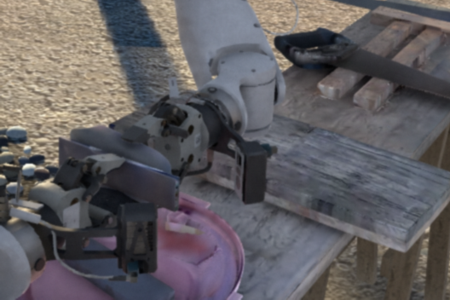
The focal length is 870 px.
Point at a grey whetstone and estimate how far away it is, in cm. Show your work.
Position in the image: (103, 139)
Endpoints: (77, 128), (167, 160)
Size in the image = √((167 - 77)² + (160 - 128)²) = 96 px
Real size ≈ 11.0 cm
Depth = focal length × real size / size in the image = 870 × 11.0 / 96 = 99.7 cm
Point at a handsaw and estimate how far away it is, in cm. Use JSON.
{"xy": [291, 47], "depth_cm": 163.2}
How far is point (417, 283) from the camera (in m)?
2.31
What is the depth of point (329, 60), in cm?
161.3
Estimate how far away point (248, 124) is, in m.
1.14
